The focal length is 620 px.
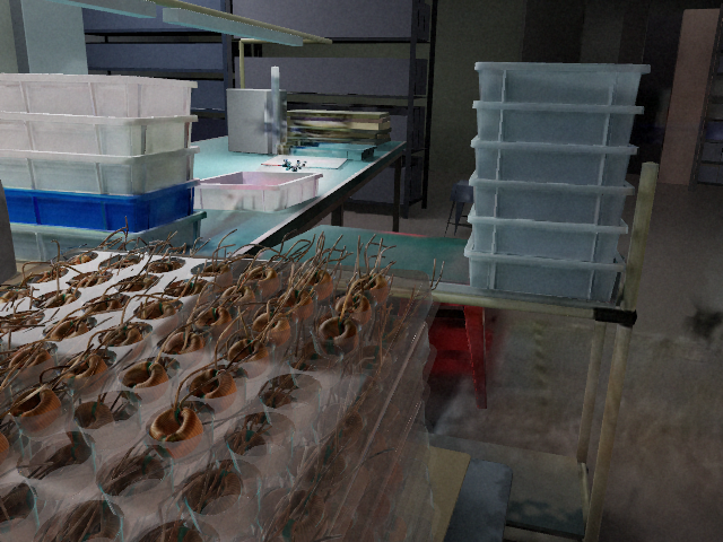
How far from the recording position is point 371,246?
1.47m

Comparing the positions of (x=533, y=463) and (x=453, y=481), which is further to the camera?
(x=533, y=463)

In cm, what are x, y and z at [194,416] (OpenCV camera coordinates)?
(-7.0, 6.1, 26.0)

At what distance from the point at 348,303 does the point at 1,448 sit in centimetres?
18.4

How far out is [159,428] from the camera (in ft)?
0.85

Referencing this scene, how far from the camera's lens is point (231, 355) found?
311 mm

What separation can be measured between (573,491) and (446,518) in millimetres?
1174

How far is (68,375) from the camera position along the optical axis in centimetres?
30.5

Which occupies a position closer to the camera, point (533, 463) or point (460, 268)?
point (460, 268)

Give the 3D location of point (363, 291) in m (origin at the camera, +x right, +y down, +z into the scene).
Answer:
(0.001, 0.012, 0.361)

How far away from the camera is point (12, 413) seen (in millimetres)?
278

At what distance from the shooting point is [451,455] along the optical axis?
53.9 centimetres

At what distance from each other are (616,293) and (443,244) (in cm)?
43.0

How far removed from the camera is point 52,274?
0.42 metres

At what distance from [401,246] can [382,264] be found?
0.485 feet

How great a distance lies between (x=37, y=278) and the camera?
16.87 inches

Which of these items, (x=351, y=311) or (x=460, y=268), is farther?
(x=460, y=268)

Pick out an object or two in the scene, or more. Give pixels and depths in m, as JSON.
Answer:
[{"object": "copper coil", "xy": [142, 374], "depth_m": 0.302}, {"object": "untrimmed coil", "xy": [87, 365], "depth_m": 0.315}]
